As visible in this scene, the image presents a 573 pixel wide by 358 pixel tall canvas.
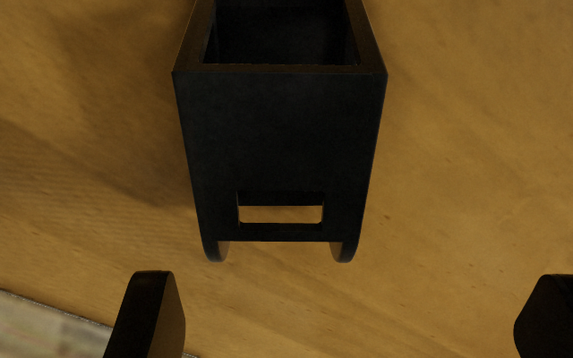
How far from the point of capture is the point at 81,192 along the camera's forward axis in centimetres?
17.1

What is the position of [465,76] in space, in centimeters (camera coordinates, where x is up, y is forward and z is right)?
(3.2, 13.9, 5.6)

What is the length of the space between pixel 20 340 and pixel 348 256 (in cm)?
16.6

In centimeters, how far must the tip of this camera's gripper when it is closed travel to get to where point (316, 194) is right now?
7.2

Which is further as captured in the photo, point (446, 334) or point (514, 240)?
point (446, 334)

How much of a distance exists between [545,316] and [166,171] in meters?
0.13

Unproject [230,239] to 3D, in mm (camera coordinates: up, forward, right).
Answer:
(-16, 120, -15)

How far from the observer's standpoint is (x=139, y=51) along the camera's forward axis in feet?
0.43

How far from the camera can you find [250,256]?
19.8 centimetres

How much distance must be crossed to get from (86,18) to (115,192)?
69 mm

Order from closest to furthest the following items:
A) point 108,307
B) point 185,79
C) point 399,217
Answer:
point 185,79 < point 399,217 < point 108,307

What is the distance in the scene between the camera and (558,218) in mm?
183

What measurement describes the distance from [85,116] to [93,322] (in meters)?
0.13

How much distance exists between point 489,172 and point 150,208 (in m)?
0.13

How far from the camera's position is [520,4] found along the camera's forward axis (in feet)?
0.41

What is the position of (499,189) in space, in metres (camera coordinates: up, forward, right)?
(-0.004, 0.172, 0.083)

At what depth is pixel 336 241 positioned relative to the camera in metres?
0.12

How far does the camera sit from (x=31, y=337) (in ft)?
0.68

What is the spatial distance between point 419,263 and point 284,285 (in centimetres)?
6.4

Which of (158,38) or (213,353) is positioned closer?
(158,38)

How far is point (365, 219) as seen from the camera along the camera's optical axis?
182 millimetres

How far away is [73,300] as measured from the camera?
8.62 inches

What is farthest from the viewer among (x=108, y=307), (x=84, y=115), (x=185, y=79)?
(x=108, y=307)

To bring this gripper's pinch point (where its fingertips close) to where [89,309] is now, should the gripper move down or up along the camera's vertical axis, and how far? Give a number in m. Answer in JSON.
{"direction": "down", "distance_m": 0.047}

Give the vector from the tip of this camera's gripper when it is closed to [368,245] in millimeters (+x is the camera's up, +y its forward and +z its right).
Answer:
(-10, 96, 22)

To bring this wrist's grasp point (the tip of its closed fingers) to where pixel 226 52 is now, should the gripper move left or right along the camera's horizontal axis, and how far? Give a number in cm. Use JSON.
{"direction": "left", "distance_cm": 3.1}
